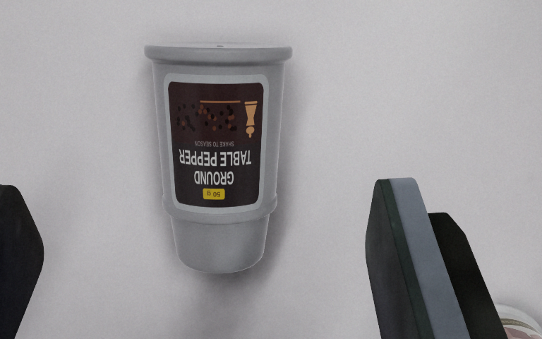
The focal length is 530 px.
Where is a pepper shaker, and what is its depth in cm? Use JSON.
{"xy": [219, 85], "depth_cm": 14.4}
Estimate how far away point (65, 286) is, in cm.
19.6
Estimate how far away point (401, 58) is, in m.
0.184
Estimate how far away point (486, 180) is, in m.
0.191
